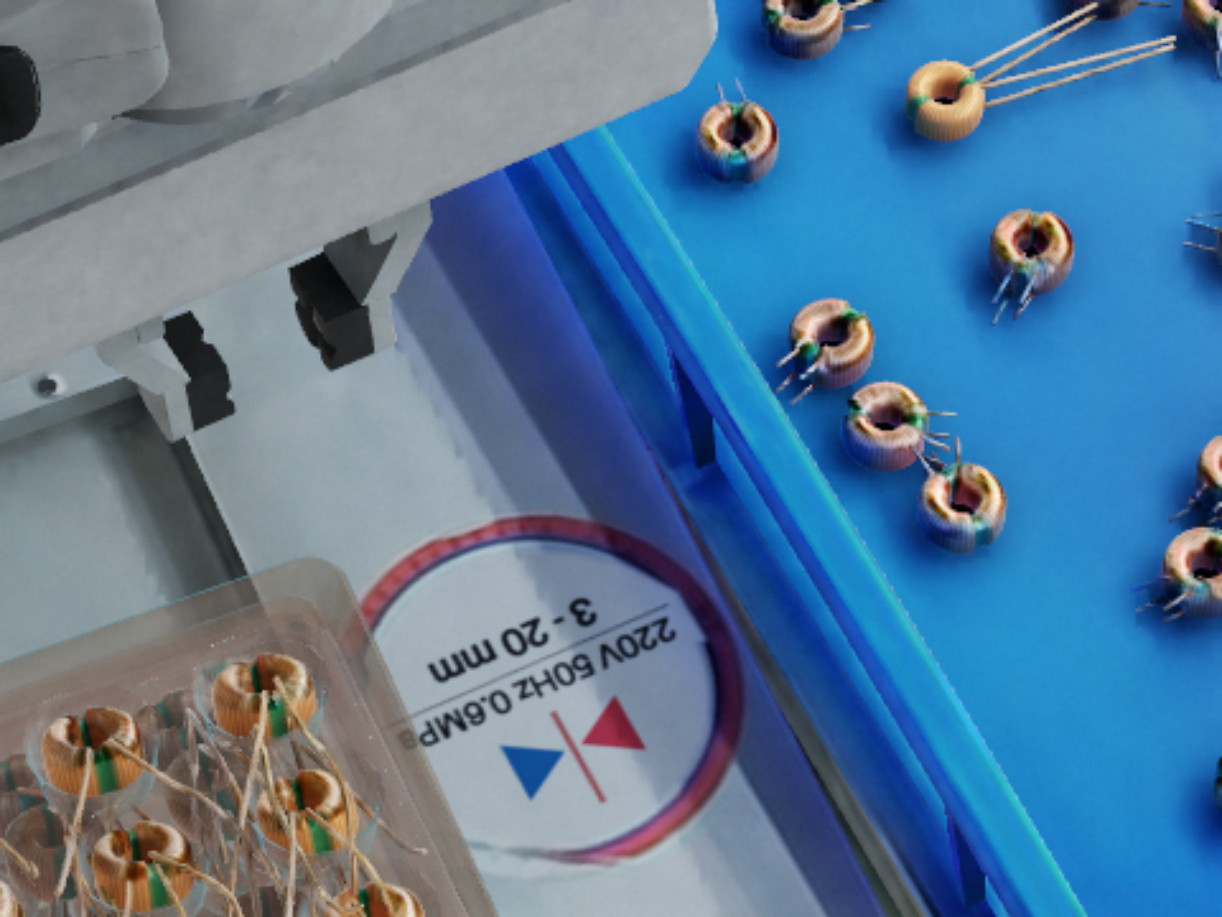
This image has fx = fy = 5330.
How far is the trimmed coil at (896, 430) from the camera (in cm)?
138.0
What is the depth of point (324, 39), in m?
0.97
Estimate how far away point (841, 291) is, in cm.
139.1
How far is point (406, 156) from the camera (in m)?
1.04
